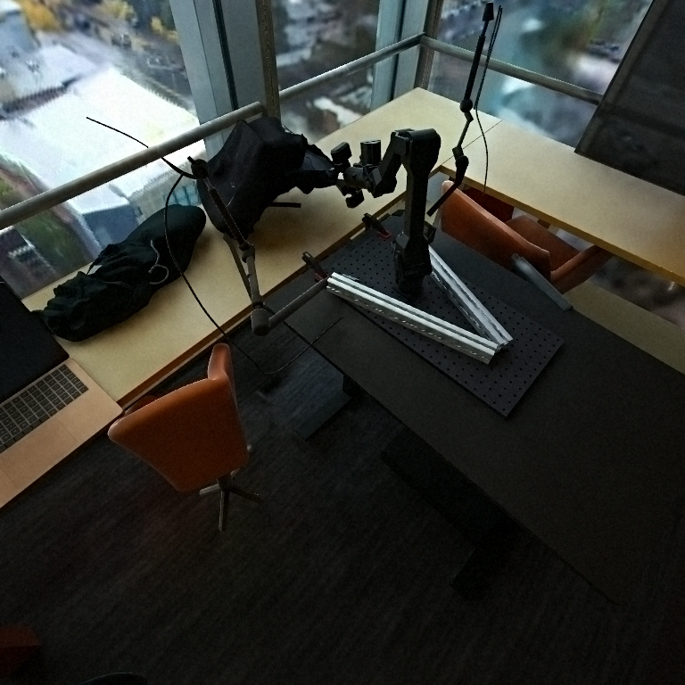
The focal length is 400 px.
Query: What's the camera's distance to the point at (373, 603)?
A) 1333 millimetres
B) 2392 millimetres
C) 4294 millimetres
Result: A) 1333 millimetres
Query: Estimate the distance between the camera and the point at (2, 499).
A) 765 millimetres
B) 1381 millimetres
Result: A) 765 millimetres
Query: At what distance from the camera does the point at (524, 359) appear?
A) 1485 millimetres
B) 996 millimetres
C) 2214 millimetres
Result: B) 996 millimetres
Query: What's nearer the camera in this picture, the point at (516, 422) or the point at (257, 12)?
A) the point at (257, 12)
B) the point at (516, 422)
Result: B) the point at (516, 422)
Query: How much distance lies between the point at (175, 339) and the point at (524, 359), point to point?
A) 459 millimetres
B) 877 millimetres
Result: B) 877 millimetres
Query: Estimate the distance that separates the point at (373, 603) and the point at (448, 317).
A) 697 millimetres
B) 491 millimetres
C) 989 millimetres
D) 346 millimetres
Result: C) 989 millimetres
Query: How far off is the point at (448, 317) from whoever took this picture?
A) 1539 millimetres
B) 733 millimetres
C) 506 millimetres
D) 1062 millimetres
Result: D) 1062 millimetres
